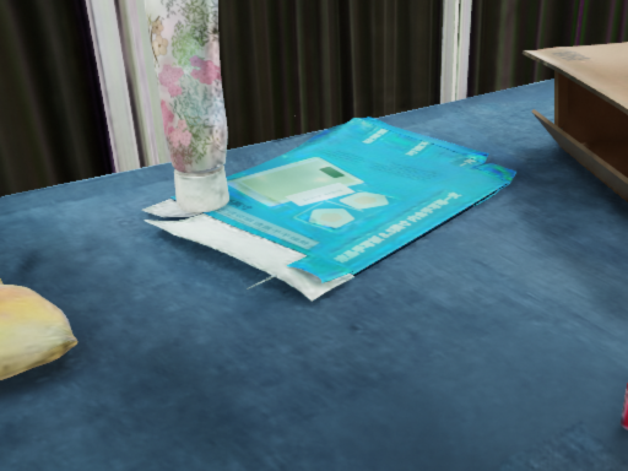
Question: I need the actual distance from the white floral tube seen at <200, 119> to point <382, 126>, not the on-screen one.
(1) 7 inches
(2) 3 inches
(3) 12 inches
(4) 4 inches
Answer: (1)

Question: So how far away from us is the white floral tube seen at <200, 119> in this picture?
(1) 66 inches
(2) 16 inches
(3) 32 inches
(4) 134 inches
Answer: (2)

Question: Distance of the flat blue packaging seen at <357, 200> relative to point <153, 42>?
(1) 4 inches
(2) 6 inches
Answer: (2)

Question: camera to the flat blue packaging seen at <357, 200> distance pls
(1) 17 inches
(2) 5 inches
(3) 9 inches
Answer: (1)

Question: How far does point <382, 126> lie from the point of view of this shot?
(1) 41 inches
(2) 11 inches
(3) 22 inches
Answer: (3)

